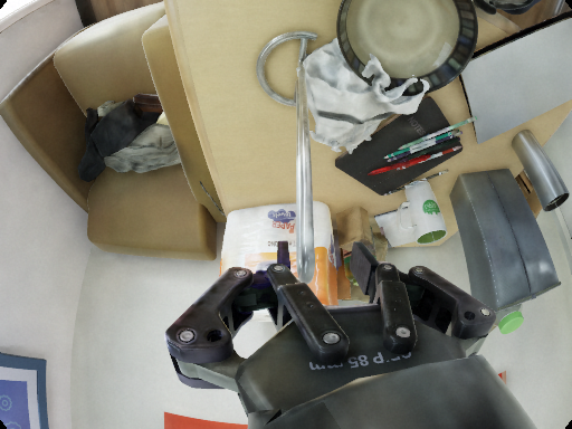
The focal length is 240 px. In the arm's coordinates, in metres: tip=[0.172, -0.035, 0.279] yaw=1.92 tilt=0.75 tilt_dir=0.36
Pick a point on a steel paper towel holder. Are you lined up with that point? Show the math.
Steel paper towel holder: at (303, 145)
Going straight down, the gripper lands at: (304, 74)
Error right in the picture: about -0.010 m
Error up in the picture: about 0.005 m, after correcting for the viewing angle (in raw pixels, the point is below the landing spot)
Picture right, in the arm's axes = (cos(yaw), sin(yaw)) = (cos(1.92), sin(1.92)) = (-0.342, 0.940)
Picture up, in the arm's axes = (-sin(yaw), cos(yaw)) = (-0.940, -0.342)
Move = error right * picture right + error up * picture up = -0.010 * (-0.342, 0.940) + 0.005 * (-0.940, -0.342) = (-0.001, -0.011) m
Target = tip + move = (0.172, -0.035) + (-0.001, -0.011) = (0.171, -0.046) m
Length of the move = sqrt((-0.001)^2 + (-0.011)^2) = 0.011 m
Lined up (within 0.02 m)? 0.011 < 0.02, so yes
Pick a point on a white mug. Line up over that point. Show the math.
White mug: at (431, 229)
Going straight down, the gripper lands at: (304, 74)
Error right in the picture: about 0.319 m
Error up in the picture: about -0.257 m
Picture right, in the arm's axes = (cos(yaw), sin(yaw)) = (cos(1.92), sin(1.92)) = (-0.342, 0.940)
Picture up, in the arm's axes = (-sin(yaw), cos(yaw)) = (-0.940, -0.342)
Move = error right * picture right + error up * picture up = 0.319 * (-0.342, 0.940) + (-0.257) * (-0.940, -0.342) = (0.132, 0.388) m
Target = tip + move = (0.172, -0.035) + (0.132, 0.388) = (0.304, 0.353) m
Length of the move = sqrt(0.132^2 + 0.388^2) = 0.410 m
Lined up to begin with (within 0.02 m)? 0.410 >= 0.02, so no
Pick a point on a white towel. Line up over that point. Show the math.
White towel: at (365, 107)
Going straight down, the gripper lands at: (304, 74)
Error right in the picture: about 0.092 m
Error up in the picture: about -0.030 m
Picture right, in the arm's axes = (cos(yaw), sin(yaw)) = (cos(1.92), sin(1.92)) = (-0.342, 0.940)
Picture up, in the arm's axes = (-sin(yaw), cos(yaw)) = (-0.940, -0.342)
Move = error right * picture right + error up * picture up = 0.092 * (-0.342, 0.940) + (-0.030) * (-0.940, -0.342) = (-0.003, 0.097) m
Target = tip + move = (0.172, -0.035) + (-0.003, 0.097) = (0.169, 0.062) m
Length of the move = sqrt((-0.003)^2 + 0.097^2) = 0.097 m
Lined up to begin with (within 0.02 m)? 0.097 >= 0.02, so no
